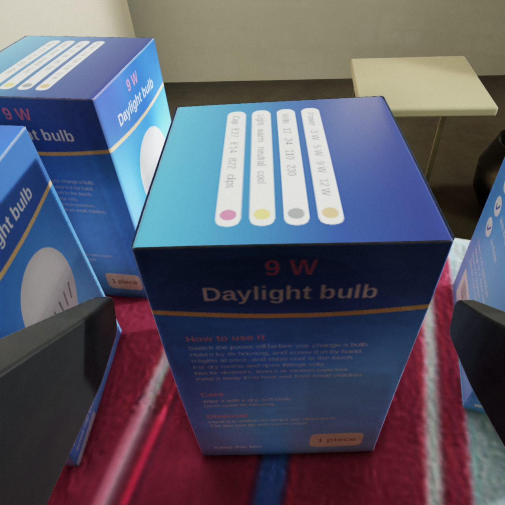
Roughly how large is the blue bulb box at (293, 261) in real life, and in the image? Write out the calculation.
Physical size ~ 12.6 cm
Edges: (285, 101), (303, 453)
Apparent size = sqrt((303 - 285)**2 + (453 - 101)**2) = 352 px
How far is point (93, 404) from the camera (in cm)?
18.5
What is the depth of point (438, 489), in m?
0.158
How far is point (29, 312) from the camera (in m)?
0.141
